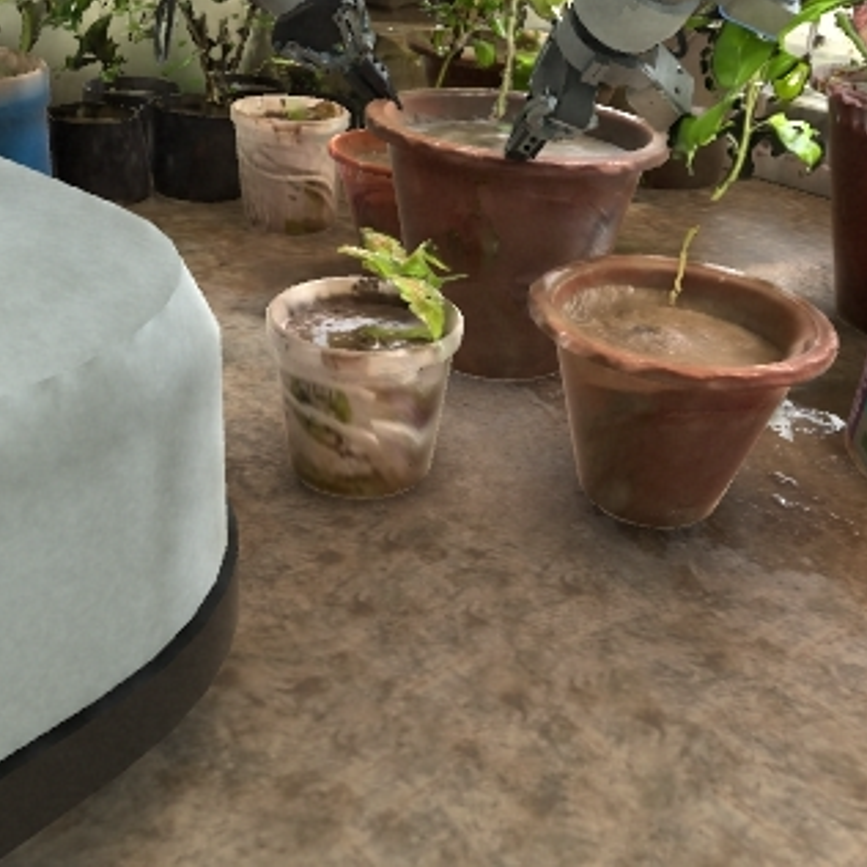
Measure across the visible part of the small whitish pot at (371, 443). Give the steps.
Actual size: about 19.2 cm
Opposite edges: (323, 490), (386, 231)
Size in the image = sqrt((386 - 323)^2 + (490 - 231)^2) = 267 px
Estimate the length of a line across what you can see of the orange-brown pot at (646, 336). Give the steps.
Actual size: about 19.3 cm
Opposite edges: (543, 274), (754, 445)
Size in the image = sqrt((754 - 543)^2 + (445 - 274)^2) = 272 px
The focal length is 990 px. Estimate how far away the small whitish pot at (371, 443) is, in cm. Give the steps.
Distance from the camera = focal length * actual size / size in the image = 990 * 19.2 / 267 = 71.2 cm
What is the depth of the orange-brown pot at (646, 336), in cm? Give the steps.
Distance from the camera = focal length * actual size / size in the image = 990 * 19.3 / 272 = 70.2 cm
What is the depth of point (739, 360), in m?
0.714
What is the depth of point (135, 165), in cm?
121.5
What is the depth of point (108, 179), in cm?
119.3
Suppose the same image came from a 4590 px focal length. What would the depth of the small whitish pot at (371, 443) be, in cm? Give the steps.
Distance from the camera = focal length * actual size / size in the image = 4590 * 19.2 / 267 = 330.1 cm
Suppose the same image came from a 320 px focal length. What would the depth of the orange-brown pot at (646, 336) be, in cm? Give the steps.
Distance from the camera = focal length * actual size / size in the image = 320 * 19.3 / 272 = 22.7 cm
